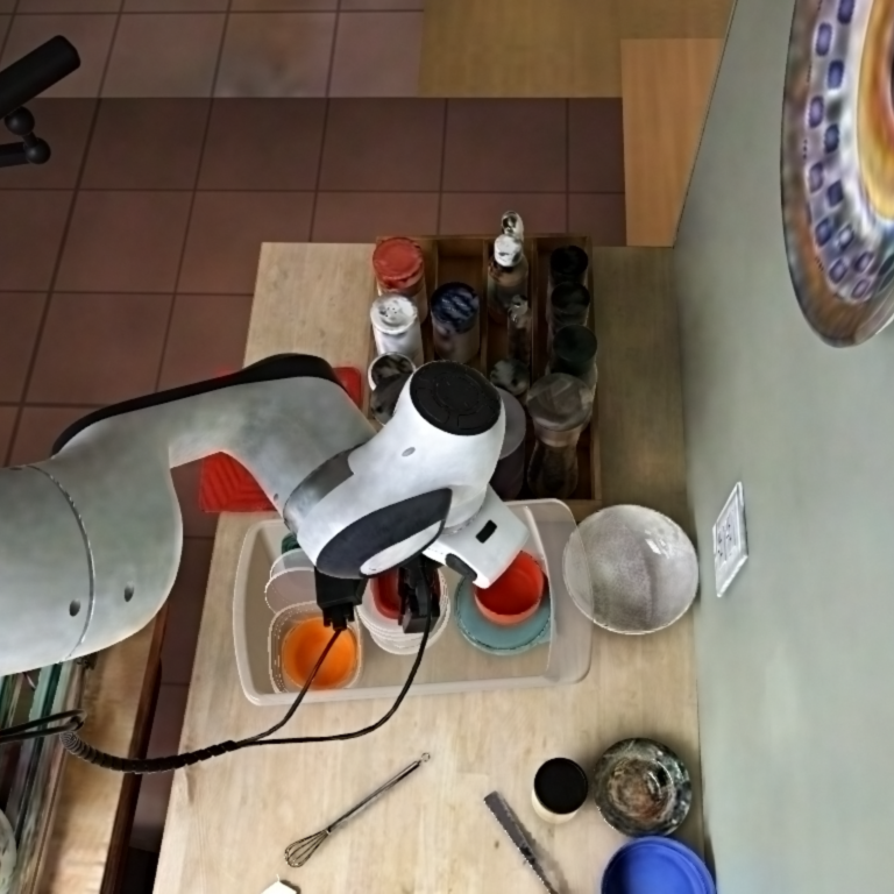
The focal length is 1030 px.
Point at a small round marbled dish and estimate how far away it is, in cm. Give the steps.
Location: (632, 767)
Opposite edges: (592, 788), (691, 788)
Size in the image = 691 − 592 = 99 px
Actual size ≈ 9.6 cm
Distance from the camera = focal length × actual size / size in the image = 1030 × 9.6 / 99 = 99.9 cm
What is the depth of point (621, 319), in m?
1.267
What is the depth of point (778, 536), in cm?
76.6
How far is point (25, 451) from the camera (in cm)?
226.4
